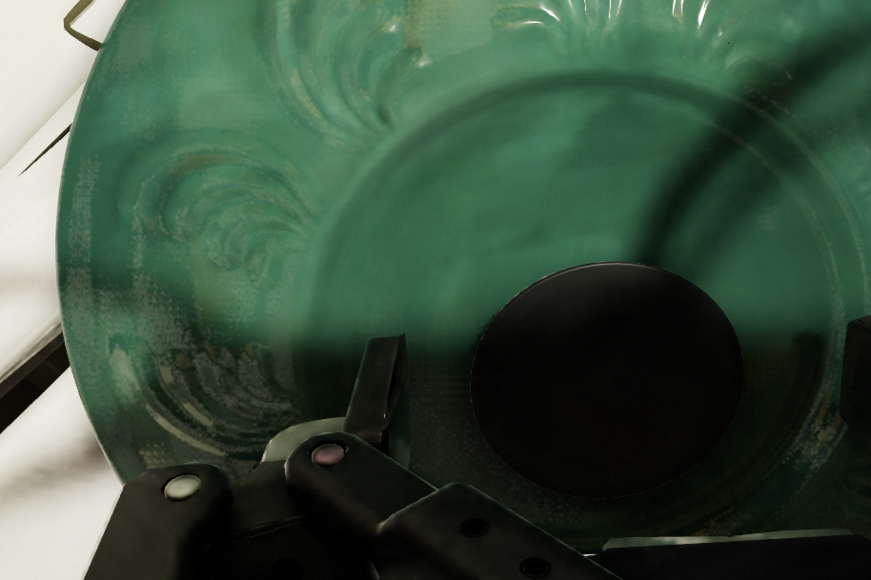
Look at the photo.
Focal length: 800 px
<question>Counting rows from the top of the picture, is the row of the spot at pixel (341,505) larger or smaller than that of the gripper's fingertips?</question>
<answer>larger</answer>
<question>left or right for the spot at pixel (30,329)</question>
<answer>left</answer>
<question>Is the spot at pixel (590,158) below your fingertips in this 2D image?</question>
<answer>no</answer>
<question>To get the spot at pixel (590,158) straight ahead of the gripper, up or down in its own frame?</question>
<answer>up</answer>
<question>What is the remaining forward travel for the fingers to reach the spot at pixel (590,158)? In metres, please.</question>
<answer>0.007</answer>
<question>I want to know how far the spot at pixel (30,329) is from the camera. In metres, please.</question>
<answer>0.195</answer>
